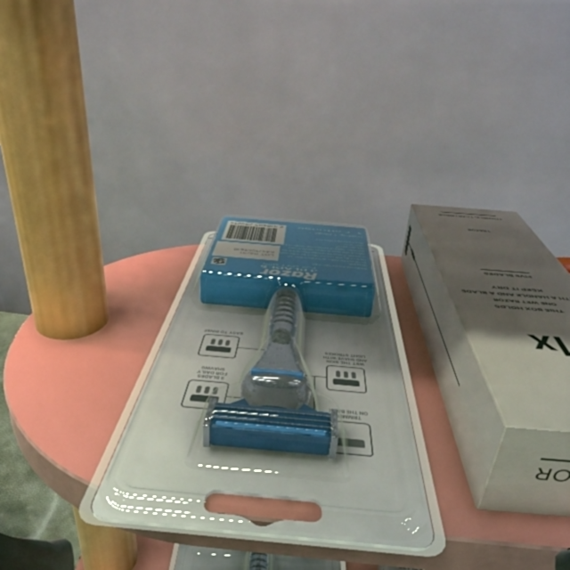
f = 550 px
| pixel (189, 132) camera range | 19.1 in |
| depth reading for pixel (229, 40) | 17.5 in |
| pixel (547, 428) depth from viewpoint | 5.8 in |
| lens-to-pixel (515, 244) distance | 10.0 in |
